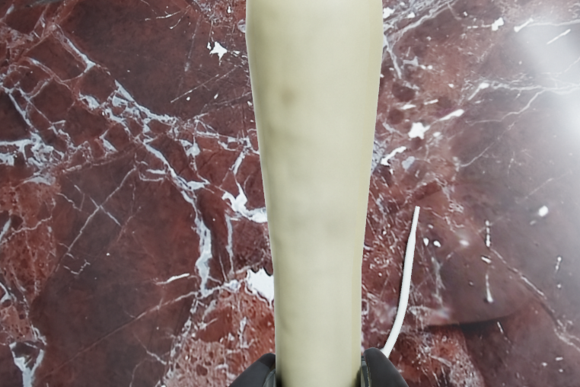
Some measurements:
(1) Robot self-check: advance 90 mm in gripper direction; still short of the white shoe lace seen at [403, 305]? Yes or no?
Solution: Yes
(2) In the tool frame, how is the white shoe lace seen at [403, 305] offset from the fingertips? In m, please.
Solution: Right: 0.033 m, then down: 0.074 m, then forward: 0.142 m
